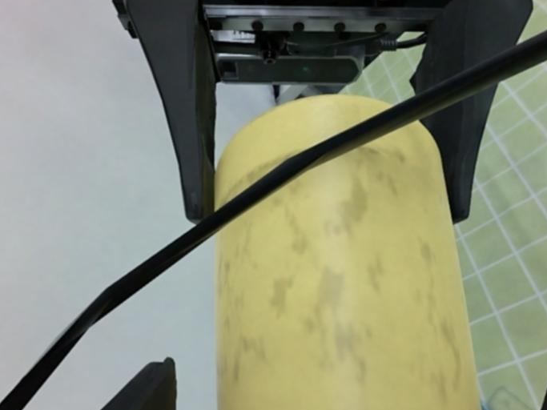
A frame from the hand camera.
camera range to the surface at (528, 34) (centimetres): 50
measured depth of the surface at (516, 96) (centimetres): 47
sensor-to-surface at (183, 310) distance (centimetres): 51
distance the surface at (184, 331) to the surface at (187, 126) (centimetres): 42
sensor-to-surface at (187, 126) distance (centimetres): 12
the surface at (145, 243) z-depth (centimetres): 54
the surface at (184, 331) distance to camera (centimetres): 50
